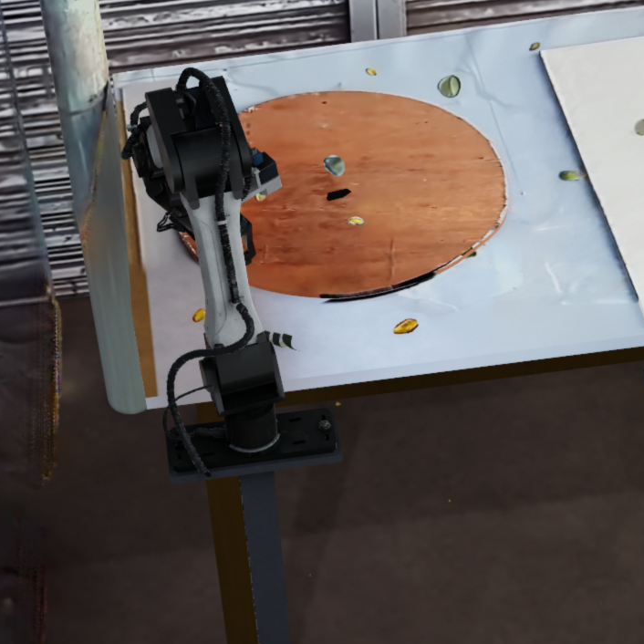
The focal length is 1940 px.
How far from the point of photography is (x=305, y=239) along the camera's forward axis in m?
2.676

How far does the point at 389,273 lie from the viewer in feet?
8.567

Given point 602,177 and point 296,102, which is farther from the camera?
point 296,102

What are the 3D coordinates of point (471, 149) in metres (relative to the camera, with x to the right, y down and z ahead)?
(0.216, -0.250, 2.813)

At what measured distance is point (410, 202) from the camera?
272.7cm

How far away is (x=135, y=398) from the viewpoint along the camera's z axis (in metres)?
3.459

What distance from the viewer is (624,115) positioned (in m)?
2.850

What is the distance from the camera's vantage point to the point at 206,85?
2145 mm

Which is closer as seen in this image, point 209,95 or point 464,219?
point 209,95

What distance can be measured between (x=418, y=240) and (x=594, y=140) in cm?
33.5

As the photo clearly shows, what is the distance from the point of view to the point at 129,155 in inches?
95.53

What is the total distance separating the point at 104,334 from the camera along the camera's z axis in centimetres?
336.6

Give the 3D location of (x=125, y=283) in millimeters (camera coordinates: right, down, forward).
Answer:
(-333, -66, 3292)

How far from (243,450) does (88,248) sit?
100.0cm

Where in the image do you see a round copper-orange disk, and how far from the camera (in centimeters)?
(418, 229), 267.9 centimeters

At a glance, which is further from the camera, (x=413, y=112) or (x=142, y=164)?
(x=413, y=112)

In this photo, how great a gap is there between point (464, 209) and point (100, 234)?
75.8cm

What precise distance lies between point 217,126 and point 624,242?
67.3 cm
